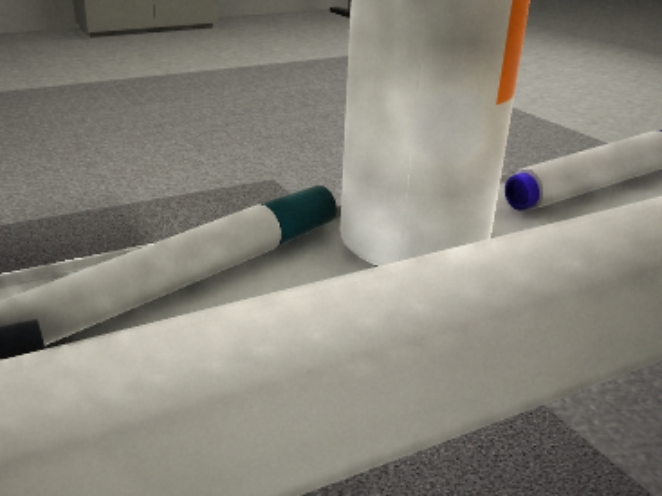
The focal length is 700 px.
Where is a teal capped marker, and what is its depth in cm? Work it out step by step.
Position in the image: (179, 260)
Edges: (111, 259), (129, 308)
Size in the image = √((129 - 111)² + (308 - 259)²) = 52 px
Real size ≈ 1.5 cm
Depth = focal length × real size / size in the image = 700 × 1.5 / 52 = 20.2 cm
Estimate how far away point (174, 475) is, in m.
0.157
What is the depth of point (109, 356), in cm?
14.7
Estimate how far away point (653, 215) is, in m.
0.207
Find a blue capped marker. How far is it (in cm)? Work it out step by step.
Position in the image: (614, 166)
Edges: (584, 151), (595, 189)
Size in the image = √((595 - 584)² + (189 - 151)²) = 40 px
Real size ≈ 1.5 cm
Depth = focal length × real size / size in the image = 700 × 1.5 / 40 = 26.2 cm
